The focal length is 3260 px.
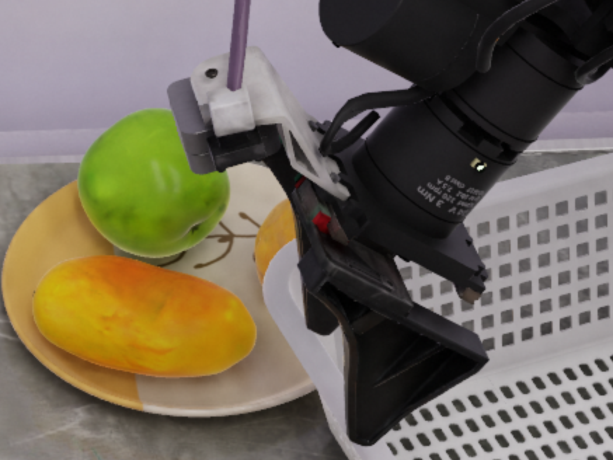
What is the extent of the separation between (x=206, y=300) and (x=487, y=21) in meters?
0.361

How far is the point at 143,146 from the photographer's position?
5.736 ft

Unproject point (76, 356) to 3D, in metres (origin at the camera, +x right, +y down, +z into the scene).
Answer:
(-0.122, 0.068, 1.733)

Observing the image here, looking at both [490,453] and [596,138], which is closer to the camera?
[490,453]

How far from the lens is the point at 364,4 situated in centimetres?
137.7

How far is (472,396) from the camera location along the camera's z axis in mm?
1738

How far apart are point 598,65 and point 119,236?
44.0cm

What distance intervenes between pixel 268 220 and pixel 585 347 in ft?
0.605

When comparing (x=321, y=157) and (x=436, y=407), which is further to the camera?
(x=436, y=407)

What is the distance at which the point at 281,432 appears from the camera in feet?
5.608

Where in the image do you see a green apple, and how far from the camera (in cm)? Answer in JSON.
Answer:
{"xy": [147, 177], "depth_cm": 174.4}

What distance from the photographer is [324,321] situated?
1.550 meters

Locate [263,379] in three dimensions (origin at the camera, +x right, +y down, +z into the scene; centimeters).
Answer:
(-2.3, 7.9, 172.8)

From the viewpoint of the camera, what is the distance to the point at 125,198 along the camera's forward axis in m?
1.746

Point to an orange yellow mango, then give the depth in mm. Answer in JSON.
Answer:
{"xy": [156, 302], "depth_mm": 1696}

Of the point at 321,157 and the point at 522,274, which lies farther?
the point at 522,274

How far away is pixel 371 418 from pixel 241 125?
6.69 inches

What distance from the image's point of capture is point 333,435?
5.610ft

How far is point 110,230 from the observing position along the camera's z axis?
176.3 cm
